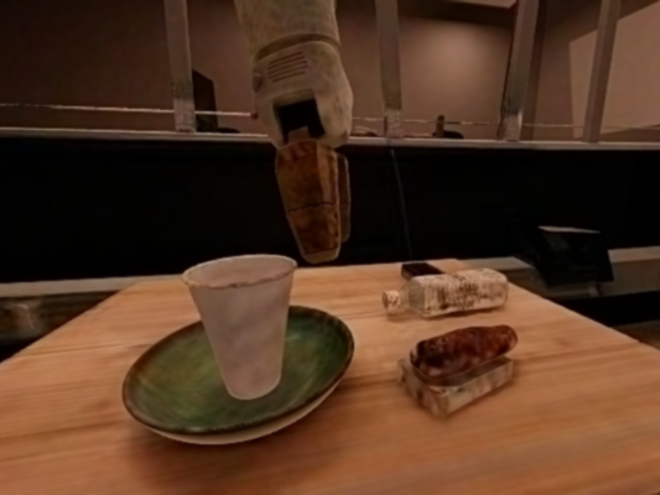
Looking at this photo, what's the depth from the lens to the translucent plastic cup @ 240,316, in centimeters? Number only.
24.3

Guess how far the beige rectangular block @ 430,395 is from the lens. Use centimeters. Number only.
25.5

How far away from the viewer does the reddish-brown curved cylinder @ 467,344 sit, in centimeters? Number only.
26.4

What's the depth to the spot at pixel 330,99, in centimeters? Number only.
22.1

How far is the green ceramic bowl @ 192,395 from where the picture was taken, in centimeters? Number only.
28.7

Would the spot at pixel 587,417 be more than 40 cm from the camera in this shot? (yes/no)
no

